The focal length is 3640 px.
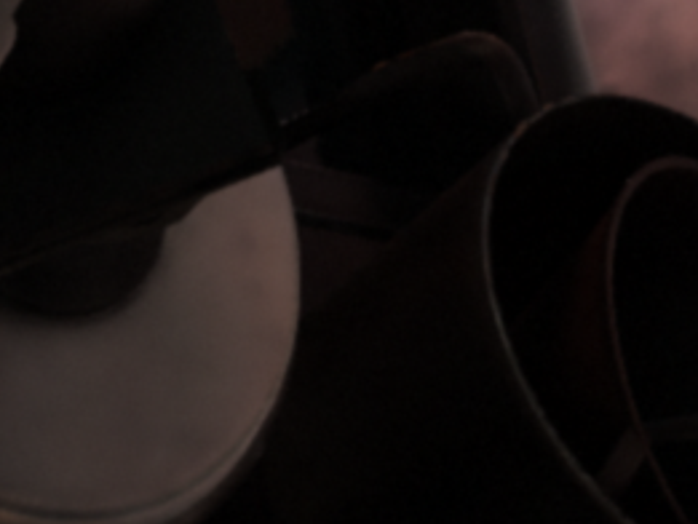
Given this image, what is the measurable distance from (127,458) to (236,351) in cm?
4.5

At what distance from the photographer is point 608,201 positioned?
3.365 ft

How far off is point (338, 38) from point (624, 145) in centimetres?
25.0

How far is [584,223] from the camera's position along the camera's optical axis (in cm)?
103.3

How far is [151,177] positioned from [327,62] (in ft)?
1.769

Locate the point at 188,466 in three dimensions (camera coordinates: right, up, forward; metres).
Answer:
(-0.036, -0.045, 0.811)

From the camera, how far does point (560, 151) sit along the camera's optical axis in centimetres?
100.0

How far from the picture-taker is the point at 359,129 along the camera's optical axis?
122.2cm

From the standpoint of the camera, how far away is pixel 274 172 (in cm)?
86.3

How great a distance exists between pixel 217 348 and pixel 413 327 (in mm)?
119

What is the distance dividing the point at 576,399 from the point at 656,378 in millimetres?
87

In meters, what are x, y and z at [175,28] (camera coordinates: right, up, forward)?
(-0.033, 0.045, 0.700)

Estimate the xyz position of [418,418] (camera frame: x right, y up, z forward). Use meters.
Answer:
(0.018, -0.040, 0.933)

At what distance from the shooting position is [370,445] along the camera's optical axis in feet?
3.108

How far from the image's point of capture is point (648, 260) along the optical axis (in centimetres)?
101.5

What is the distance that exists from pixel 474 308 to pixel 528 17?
316 mm

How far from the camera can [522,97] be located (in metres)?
0.973

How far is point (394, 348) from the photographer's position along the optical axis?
3.094ft
